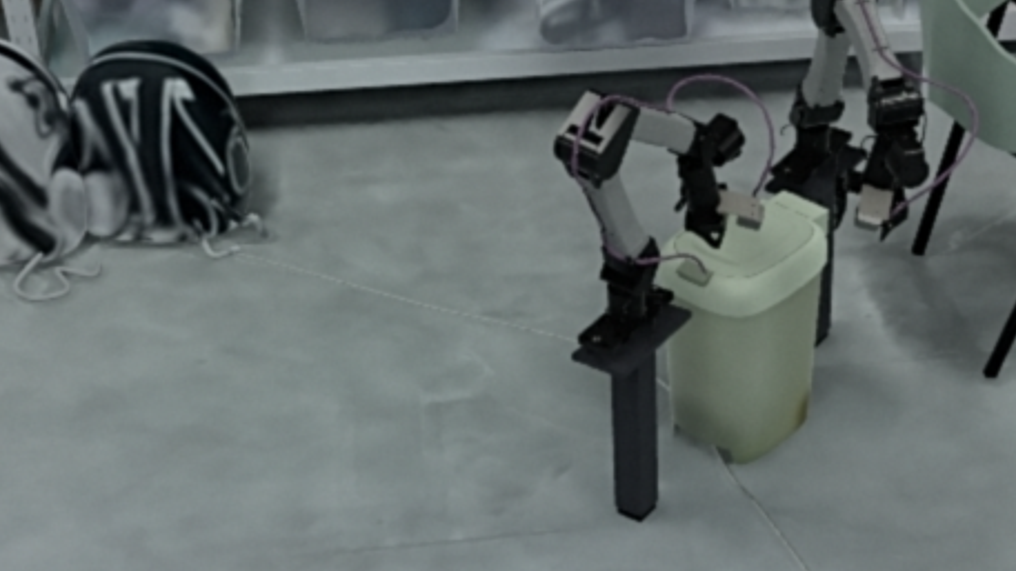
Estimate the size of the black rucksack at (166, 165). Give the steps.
True size ≈ 41.6 cm
Endpoints: (146, 38), (179, 242)
Size in the image = √((179 − 146)² + (242 − 38)²) = 207 px
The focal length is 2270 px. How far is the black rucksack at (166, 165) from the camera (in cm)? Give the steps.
Distance = focal length × true size / size in the image = 2270 × 41.6 / 207 = 456.2 cm
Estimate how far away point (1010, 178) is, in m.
4.91
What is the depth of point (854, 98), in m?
5.18
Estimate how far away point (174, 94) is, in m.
4.53
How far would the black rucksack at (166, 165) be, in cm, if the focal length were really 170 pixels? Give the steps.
Distance = focal length × true size / size in the image = 170 × 41.6 / 207 = 34.2 cm
